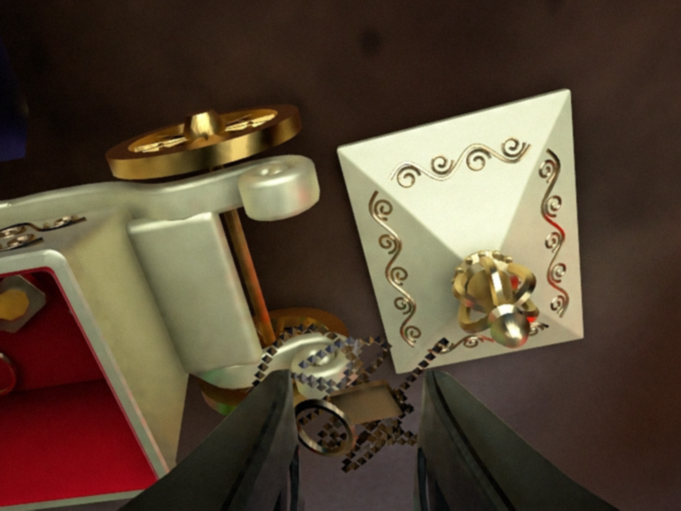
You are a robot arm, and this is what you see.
Query: How much is the distance from the gold ring near (13, 366) to the cream lid near (482, 263)?
Result: Around 14.4 cm, point to point.
Query: How much is the distance from the gold jewellery near (354, 398) to the spot at (72, 469)?
Result: That's roughly 9.4 cm.
Query: Need depth of the cream lid near (482, 263) from the camera.
Result: The cream lid near (482, 263) sits about 14.7 cm away.
Query: The gold ring near (13, 366) or the gold jewellery near (354, 398): which one is nearer the camera?
Result: It's the gold jewellery.
Query: Distance of the spot at (153, 216) from the lens?
Result: Close to 12.7 cm.
Query: How far off is the spot at (504, 444) from whoever took this picture?
Result: Maybe 5.6 cm.
